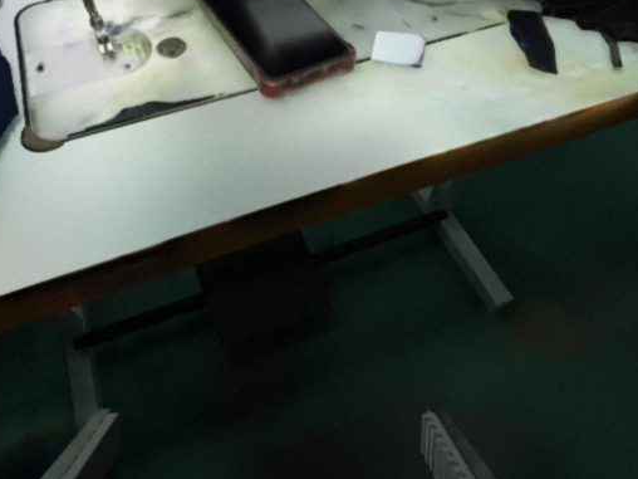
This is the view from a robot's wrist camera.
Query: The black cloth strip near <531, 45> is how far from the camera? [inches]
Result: 14.9 inches
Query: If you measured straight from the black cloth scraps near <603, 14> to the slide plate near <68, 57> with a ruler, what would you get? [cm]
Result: 44.7 centimetres
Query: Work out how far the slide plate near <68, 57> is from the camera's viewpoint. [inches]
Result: 13.7 inches
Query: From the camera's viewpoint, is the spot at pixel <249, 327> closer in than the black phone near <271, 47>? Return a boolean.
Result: false
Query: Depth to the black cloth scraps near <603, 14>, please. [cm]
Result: 39.5 centimetres
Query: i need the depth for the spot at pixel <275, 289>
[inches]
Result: 40.1 inches
